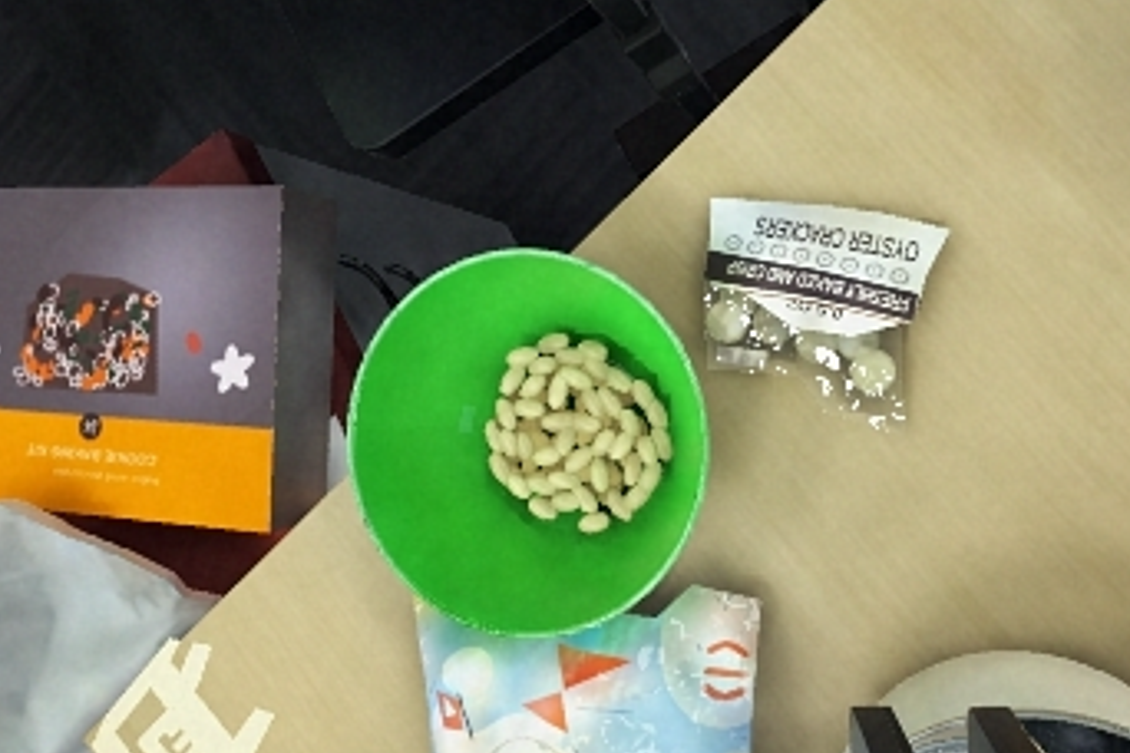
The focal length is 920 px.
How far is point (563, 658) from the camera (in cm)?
39.6
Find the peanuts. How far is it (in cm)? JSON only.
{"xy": [612, 437], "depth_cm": 41.5}
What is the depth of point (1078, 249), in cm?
38.5
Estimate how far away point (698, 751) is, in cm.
38.0
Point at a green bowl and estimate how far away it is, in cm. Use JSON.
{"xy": [434, 364], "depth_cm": 41.9}
